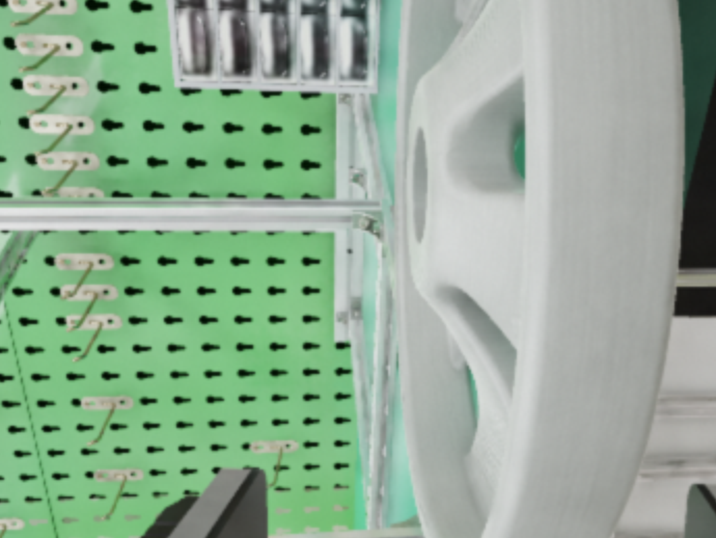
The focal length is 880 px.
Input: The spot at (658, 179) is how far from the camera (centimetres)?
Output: 18.8cm
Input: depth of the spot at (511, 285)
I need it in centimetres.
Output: 27.3cm
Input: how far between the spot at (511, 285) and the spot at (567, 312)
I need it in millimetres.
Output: 82mm
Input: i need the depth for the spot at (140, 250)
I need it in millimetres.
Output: 1270mm
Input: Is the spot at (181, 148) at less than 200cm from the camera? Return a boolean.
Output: true
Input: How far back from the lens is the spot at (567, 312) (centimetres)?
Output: 19.1cm
